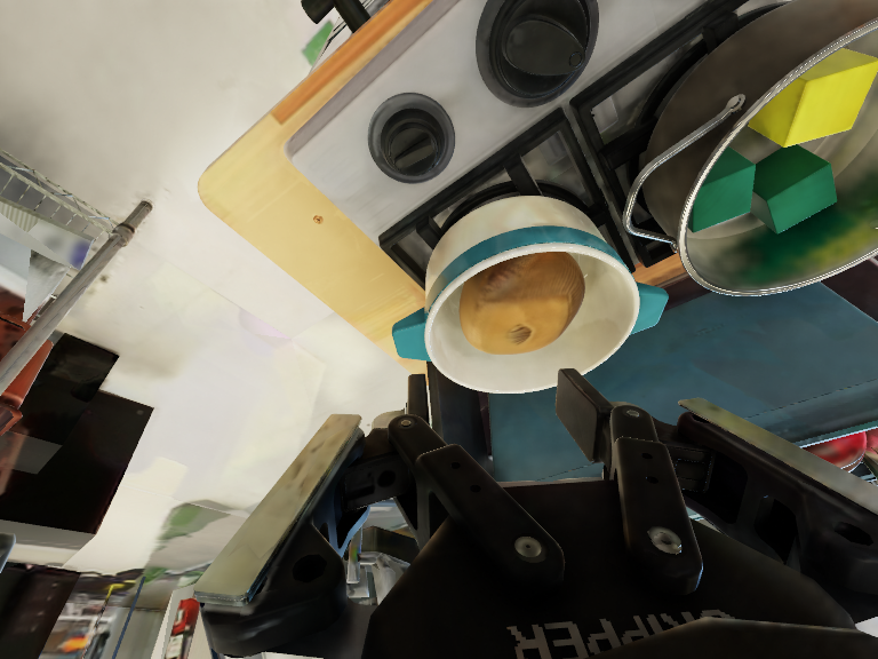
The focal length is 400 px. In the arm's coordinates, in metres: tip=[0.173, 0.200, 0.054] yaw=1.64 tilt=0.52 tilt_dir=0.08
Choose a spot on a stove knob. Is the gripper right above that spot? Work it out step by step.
Stove knob: at (423, 149)
Where the gripper would land: (462, 238)
Error right in the image ≈ -0.024 m
Error up in the image ≈ 0.054 m
Image right, in the arm's axes = (cos(yaw), sin(yaw)) = (cos(1.64), sin(1.64)) = (-0.069, 0.998)
Image up, in the arm's axes = (-sin(yaw), cos(yaw)) = (-0.998, -0.069)
Move = error right * image right + error up * image up = -0.024 * (-0.069, 0.998) + 0.054 * (-0.998, -0.069) = (-0.052, -0.028) m
Goal = tip + move = (0.173, 0.200) + (-0.052, -0.028) = (0.121, 0.172) m
Distance to move = sqrt((-0.052)^2 + (-0.028)^2) = 0.059 m
Lined up (within 0.02 m)? 0.059 >= 0.02, so no
